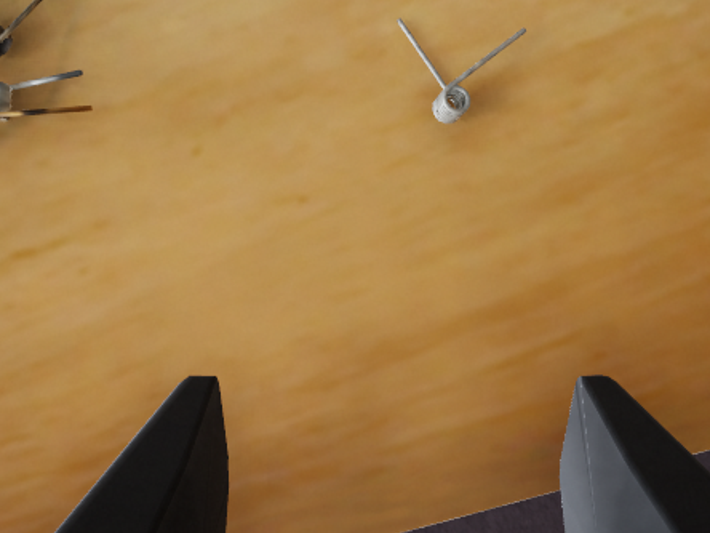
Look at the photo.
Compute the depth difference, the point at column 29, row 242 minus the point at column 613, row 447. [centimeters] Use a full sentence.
Subtracting the depth of the point at column 613, row 447 from that of the point at column 29, row 242 gives 5.5 cm.
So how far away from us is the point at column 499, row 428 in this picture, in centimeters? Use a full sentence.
The estimated depth of the point at column 499, row 428 from the camera is 13.0 cm.
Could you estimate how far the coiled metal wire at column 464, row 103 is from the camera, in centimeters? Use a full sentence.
The coiled metal wire at column 464, row 103 is at a depth of 13.0 cm.
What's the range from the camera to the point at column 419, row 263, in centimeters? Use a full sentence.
Measured from the camera, the point at column 419, row 263 is 13.2 cm away.
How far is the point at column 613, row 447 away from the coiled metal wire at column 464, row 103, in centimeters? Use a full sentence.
A straight line from the point at column 613, row 447 to the coiled metal wire at column 464, row 103 would be 6.4 cm long.
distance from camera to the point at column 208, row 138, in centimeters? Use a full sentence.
Measured from the camera, the point at column 208, row 138 is 13.3 cm away.
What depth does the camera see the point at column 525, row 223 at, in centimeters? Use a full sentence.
In camera coordinates, the point at column 525, row 223 has a depth of 13.2 cm.
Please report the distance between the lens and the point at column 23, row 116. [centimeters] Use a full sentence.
The photo places the point at column 23, row 116 at a depth of 13.3 cm.
